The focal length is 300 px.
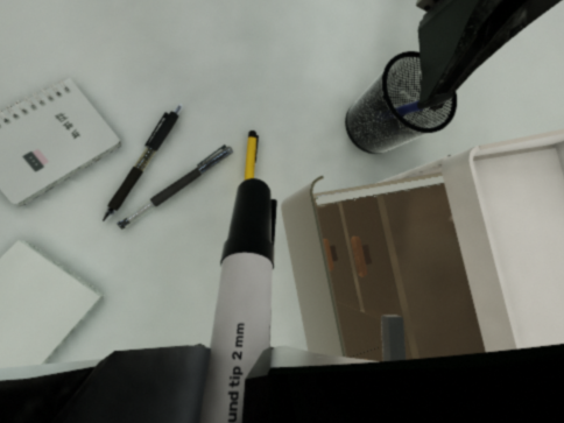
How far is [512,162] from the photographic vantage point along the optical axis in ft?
0.585

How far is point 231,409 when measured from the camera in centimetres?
6.3

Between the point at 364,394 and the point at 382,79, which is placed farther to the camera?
the point at 382,79

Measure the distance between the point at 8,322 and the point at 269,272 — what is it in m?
0.305

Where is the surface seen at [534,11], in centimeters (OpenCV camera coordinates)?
(19.5, -15.5, 22.8)

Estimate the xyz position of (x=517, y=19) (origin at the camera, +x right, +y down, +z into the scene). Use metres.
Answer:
(0.187, -0.152, 0.234)

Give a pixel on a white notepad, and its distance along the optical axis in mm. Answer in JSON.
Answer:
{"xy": [16, 138], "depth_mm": 286}

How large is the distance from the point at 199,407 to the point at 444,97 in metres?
0.293

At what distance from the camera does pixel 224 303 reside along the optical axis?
0.079 meters

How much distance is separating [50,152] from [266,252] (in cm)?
30.9

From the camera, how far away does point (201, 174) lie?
1.089 feet

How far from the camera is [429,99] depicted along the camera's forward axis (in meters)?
0.276

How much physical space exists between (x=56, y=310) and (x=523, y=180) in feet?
1.244

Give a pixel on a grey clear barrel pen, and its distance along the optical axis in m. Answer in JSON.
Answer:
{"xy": [164, 195], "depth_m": 0.317}

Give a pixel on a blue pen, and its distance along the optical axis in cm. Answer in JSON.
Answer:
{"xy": [420, 106], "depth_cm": 29.5}

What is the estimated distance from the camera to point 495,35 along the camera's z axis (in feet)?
0.799

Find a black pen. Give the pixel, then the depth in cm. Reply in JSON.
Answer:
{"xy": [125, 189], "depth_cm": 30.7}

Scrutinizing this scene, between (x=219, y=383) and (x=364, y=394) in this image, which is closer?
(x=364, y=394)

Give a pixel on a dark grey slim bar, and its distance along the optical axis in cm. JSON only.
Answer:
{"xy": [389, 343], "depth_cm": 20.0}

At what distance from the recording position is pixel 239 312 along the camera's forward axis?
7.6cm

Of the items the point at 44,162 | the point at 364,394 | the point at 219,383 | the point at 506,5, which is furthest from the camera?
the point at 44,162

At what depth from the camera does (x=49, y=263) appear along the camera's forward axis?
0.911 ft
